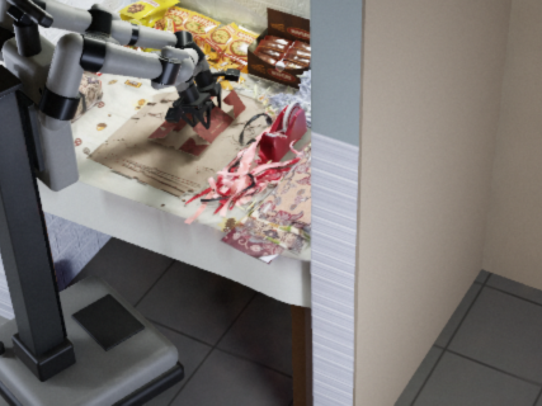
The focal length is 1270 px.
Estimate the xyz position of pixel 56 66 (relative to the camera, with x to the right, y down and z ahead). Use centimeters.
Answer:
(-52.9, -33.6, 313.2)

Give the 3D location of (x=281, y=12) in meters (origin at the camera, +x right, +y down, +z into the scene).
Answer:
(0.032, -0.594, 3.958)

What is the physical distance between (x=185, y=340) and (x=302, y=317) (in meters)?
0.74

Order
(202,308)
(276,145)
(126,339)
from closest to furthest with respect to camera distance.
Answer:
1. (276,145)
2. (126,339)
3. (202,308)

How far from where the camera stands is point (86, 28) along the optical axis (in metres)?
3.48

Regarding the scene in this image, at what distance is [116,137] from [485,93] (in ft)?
3.62

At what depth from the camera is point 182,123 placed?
149.47 inches

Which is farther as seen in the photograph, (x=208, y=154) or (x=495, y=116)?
(x=495, y=116)

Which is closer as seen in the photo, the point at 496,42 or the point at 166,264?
the point at 496,42

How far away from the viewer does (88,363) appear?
3.87 m

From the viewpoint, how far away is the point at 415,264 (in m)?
3.69

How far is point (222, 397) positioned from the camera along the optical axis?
399.8 cm

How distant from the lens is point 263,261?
3.36 metres

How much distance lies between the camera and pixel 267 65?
12.947 ft

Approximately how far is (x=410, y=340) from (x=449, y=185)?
1.660 ft

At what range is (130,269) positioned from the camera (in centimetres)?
445.1

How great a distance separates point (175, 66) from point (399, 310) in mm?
993
